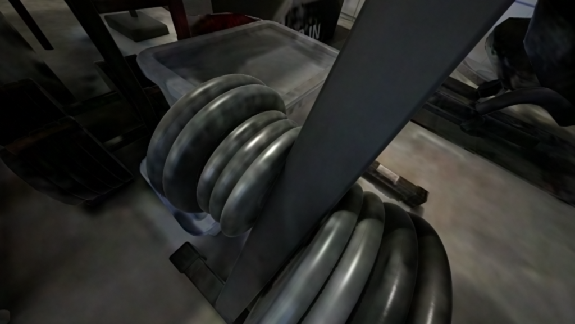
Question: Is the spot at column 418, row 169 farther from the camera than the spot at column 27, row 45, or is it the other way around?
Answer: the spot at column 418, row 169

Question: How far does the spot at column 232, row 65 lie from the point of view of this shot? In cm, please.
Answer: 34.6 centimeters

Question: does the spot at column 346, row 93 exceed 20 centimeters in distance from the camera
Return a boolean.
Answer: false

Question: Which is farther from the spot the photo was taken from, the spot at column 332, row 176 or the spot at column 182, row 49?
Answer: the spot at column 182, row 49

